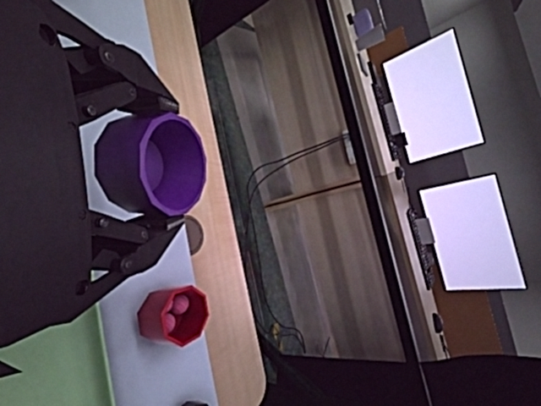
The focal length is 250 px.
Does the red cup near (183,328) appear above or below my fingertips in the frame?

Below.

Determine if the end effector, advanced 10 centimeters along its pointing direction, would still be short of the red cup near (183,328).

No.

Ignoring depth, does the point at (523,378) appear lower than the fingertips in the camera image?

Yes.

